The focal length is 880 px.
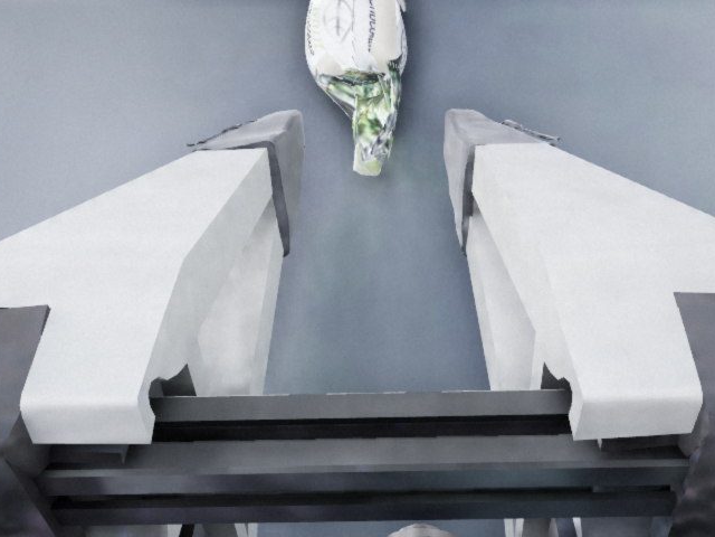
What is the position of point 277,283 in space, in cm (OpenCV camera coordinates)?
(-1.3, 0.3, 14.9)

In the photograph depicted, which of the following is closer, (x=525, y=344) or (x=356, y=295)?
(x=525, y=344)

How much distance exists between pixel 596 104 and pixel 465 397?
11.5 cm

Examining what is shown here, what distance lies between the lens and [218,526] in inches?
4.63

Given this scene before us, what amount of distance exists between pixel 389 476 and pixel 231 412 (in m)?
0.02

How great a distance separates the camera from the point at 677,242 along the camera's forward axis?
3.68 inches

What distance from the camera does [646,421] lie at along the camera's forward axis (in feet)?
0.26

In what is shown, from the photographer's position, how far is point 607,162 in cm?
18.3

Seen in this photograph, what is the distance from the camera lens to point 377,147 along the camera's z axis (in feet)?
0.57

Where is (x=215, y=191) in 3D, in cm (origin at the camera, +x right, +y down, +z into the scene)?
(-1.9, -1.0, 11.7)

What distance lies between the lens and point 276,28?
200 mm

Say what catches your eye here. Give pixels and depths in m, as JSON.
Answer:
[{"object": "candy", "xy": [365, 105], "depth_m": 0.177}]

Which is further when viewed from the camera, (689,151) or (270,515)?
(689,151)

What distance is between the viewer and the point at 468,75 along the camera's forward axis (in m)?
0.19

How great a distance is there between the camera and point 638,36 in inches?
7.59

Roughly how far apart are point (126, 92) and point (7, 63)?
29 mm

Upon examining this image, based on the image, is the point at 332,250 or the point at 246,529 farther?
the point at 332,250
